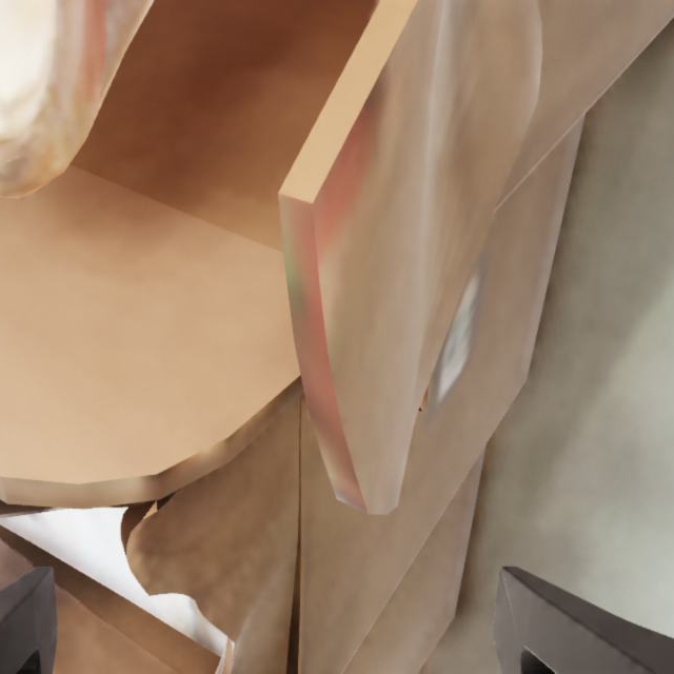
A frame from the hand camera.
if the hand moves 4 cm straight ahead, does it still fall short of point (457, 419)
yes
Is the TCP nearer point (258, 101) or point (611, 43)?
point (258, 101)
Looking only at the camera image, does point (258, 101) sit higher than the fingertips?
yes
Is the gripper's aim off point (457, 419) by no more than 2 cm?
no
